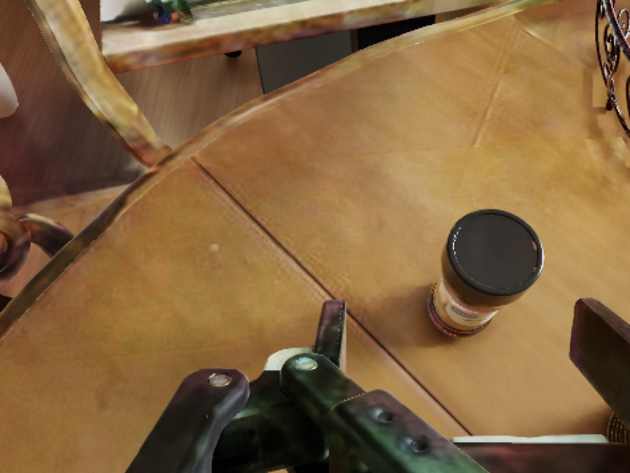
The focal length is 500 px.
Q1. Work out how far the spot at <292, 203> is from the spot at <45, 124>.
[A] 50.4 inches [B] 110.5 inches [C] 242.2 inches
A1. A

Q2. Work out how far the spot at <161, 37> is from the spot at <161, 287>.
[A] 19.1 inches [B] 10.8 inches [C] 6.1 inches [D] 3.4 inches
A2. B

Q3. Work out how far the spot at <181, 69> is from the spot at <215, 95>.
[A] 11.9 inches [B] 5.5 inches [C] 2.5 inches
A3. B

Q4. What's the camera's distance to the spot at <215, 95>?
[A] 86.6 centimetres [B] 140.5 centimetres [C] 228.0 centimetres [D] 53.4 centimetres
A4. B

